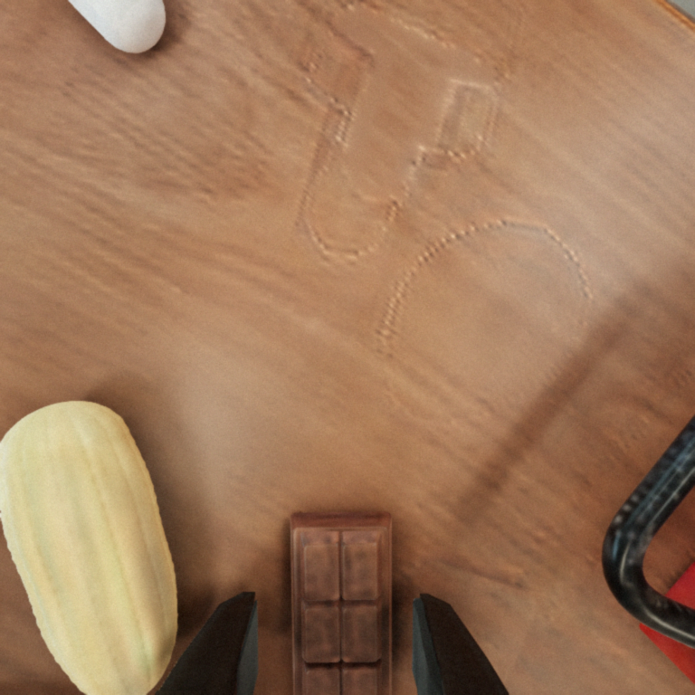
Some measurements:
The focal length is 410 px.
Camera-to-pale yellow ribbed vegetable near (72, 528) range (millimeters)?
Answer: Roughly 101 millimetres.
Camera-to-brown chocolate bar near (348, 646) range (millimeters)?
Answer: Roughly 128 millimetres.
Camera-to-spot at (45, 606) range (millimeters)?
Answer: Roughly 102 millimetres.
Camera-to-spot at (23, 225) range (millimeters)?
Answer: Roughly 128 millimetres.
